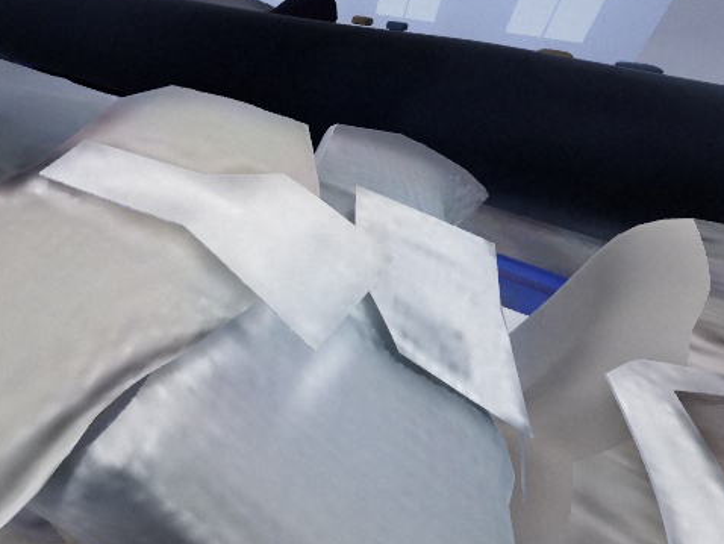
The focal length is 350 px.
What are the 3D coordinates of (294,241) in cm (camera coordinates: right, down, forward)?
(-1.8, -0.8, 8.4)

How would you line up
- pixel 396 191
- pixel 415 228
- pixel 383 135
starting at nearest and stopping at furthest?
pixel 415 228
pixel 396 191
pixel 383 135

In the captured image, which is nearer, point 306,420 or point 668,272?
point 306,420

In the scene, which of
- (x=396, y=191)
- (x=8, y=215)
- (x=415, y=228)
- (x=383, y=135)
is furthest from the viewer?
(x=383, y=135)

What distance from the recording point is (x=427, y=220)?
0.483ft

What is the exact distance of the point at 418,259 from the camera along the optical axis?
135 millimetres

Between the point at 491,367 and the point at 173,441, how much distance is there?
92mm

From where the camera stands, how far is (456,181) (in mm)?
213

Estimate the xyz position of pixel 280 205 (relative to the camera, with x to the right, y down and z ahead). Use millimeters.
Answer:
(-22, -18, 88)

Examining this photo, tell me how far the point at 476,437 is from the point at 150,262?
97mm

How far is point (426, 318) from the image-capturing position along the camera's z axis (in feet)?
0.397

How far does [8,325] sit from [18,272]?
0.056ft

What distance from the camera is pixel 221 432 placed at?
8.8 centimetres

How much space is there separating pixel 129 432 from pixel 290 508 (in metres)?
0.045

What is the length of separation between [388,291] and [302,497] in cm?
6.4

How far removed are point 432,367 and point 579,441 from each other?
2.27 inches

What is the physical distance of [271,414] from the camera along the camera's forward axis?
0.093 meters

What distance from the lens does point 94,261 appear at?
7.7cm

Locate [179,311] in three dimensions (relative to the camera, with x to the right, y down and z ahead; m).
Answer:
(-0.049, 0.010, 0.085)

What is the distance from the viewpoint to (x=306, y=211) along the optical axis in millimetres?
90

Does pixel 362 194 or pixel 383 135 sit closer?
pixel 362 194

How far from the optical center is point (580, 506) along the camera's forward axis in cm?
12.6

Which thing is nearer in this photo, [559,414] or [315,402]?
[315,402]
